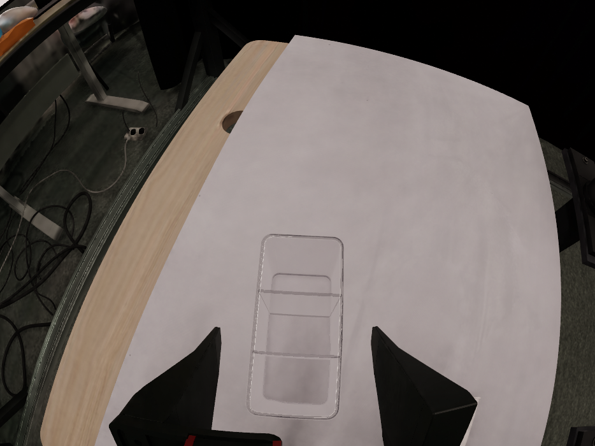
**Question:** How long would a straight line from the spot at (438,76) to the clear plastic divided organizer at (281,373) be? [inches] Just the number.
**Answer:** 21.1

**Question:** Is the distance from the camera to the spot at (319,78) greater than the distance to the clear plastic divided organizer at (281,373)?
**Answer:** Yes

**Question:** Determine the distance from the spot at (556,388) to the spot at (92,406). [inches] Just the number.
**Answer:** 54.8

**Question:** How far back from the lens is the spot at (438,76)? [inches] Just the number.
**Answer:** 18.2

